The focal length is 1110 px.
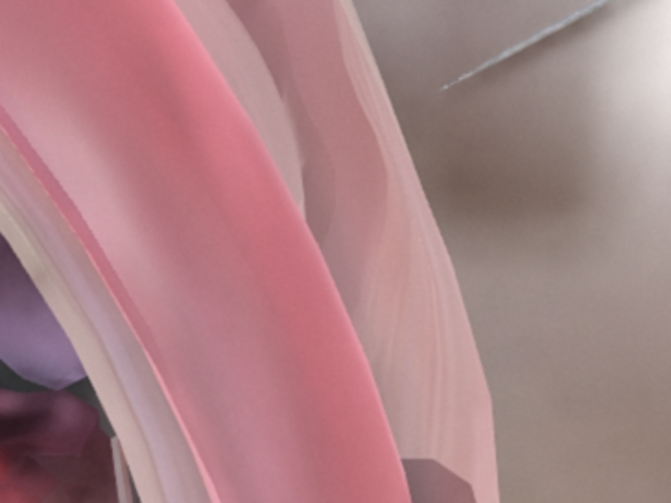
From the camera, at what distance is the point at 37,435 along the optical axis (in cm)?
19.7

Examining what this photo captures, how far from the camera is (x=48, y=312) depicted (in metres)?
0.21

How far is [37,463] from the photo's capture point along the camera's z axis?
0.617 ft

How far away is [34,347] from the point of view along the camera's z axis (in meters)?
0.21
